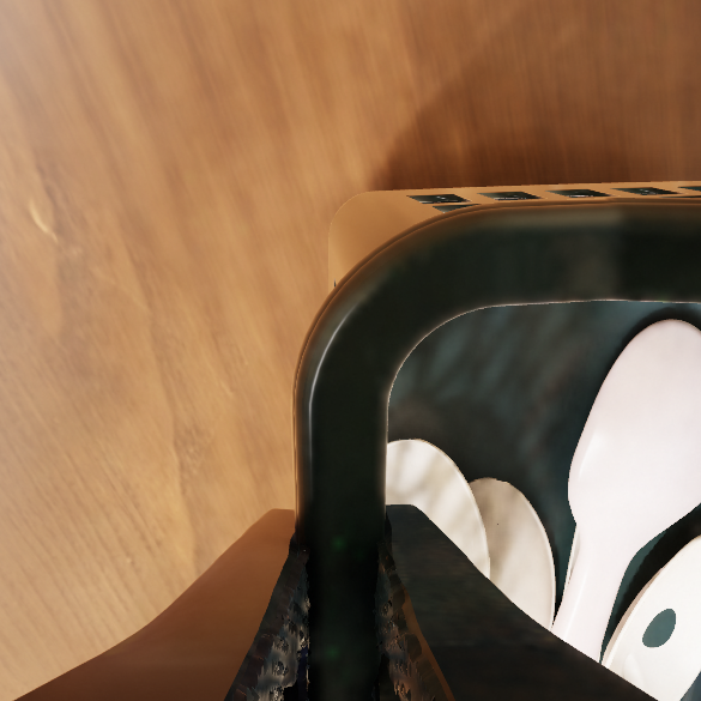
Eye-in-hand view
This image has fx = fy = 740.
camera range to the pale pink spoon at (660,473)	0.154 metres
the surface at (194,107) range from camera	0.140 metres
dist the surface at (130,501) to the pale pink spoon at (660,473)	0.120 metres
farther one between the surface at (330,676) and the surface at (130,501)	The surface at (130,501)
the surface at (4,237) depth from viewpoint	0.145 metres
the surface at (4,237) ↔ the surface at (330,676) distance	0.112 metres
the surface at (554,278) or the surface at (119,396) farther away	The surface at (119,396)
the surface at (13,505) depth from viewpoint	0.173 metres
